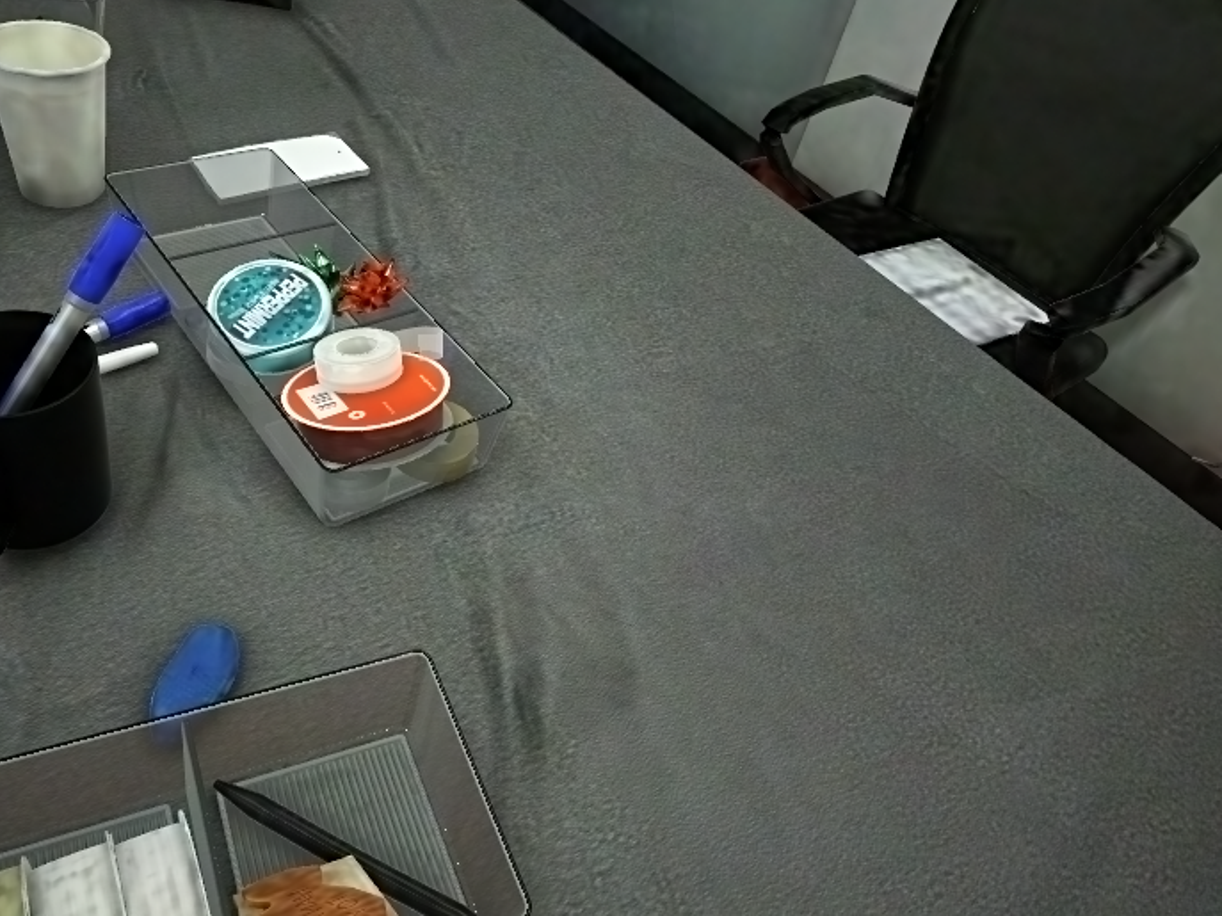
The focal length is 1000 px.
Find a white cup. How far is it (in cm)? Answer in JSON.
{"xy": [54, 134], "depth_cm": 72.0}
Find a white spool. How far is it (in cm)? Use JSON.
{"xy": [159, 884], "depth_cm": 35.0}
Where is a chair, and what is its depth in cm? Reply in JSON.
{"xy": [1125, 27], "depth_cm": 136.2}
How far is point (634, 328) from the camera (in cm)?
79.0
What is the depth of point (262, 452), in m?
0.619
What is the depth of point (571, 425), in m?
0.691
